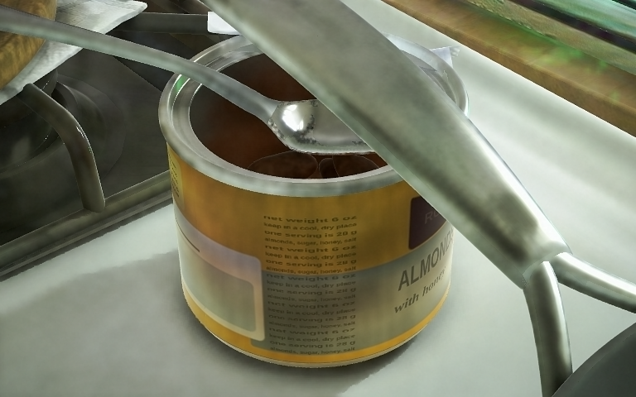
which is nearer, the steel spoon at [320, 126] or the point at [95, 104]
the steel spoon at [320, 126]
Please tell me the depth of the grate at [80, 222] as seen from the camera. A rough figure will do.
about 0.39 m
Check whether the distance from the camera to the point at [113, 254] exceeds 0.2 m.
yes
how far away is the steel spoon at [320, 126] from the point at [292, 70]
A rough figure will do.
about 0.08 m
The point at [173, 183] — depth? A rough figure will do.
about 0.34 m
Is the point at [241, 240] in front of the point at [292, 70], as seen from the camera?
no
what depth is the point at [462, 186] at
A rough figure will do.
about 0.25 m
